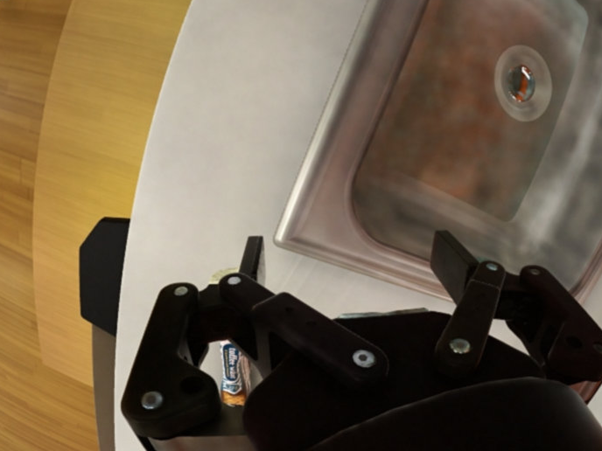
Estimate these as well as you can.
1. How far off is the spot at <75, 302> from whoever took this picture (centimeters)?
about 127.6 cm
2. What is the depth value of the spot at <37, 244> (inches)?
about 45.7 in
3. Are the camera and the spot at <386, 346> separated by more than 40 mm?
yep
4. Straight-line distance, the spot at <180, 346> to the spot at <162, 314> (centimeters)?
about 1.5 cm
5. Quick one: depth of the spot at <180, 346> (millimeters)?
about 87 mm
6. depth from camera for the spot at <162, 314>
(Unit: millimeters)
about 97 mm
